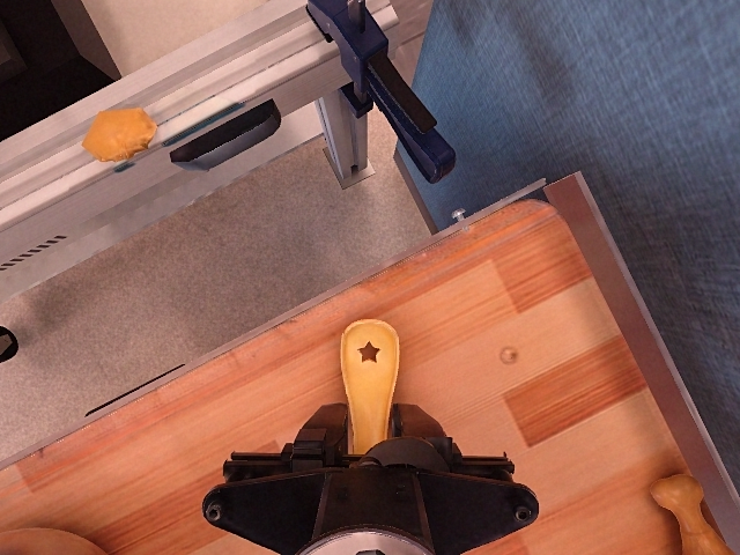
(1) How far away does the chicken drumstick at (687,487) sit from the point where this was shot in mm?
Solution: 201
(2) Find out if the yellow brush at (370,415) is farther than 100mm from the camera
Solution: Yes
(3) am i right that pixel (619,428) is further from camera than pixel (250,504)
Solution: Yes
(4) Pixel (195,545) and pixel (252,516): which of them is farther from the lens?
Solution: pixel (195,545)
